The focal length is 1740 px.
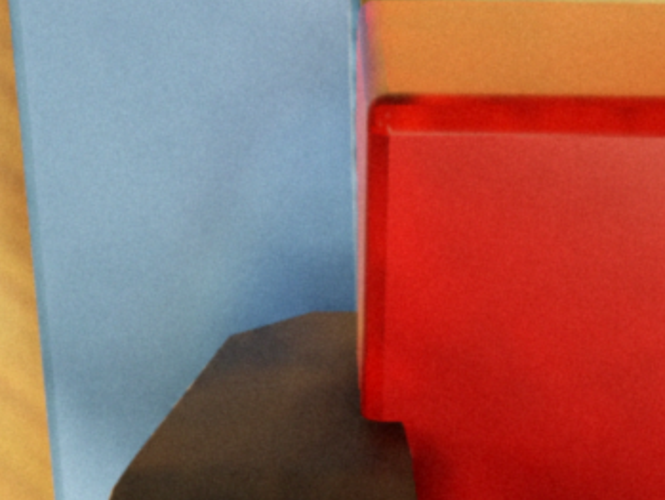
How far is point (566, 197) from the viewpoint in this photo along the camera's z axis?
0.329 feet

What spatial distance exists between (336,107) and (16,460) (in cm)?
6.5

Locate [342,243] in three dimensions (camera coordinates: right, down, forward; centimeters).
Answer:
(0.1, -0.1, 14.8)

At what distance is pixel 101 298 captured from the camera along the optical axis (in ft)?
0.490

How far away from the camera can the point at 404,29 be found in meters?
0.116

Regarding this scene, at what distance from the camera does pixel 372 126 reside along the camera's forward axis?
99 millimetres

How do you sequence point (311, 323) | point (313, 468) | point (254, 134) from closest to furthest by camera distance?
1. point (313, 468)
2. point (311, 323)
3. point (254, 134)

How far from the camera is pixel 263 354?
117mm

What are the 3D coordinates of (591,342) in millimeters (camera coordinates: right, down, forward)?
(15, 6, 103)

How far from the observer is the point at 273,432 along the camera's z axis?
10.3 cm

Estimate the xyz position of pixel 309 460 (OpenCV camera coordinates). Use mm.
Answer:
(-1, 12, 99)

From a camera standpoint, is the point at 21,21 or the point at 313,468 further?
the point at 21,21

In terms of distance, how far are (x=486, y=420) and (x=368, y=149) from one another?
0.018 m

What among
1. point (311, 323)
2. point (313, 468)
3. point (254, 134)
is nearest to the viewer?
point (313, 468)

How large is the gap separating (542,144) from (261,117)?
4.8 centimetres

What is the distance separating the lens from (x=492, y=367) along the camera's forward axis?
0.340 ft

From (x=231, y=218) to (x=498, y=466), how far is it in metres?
0.048

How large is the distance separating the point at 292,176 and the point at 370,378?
0.044 metres

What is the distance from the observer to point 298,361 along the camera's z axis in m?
0.115

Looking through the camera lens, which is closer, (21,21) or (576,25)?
(576,25)

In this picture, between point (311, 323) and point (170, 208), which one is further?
point (170, 208)

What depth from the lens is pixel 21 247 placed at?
0.585 ft
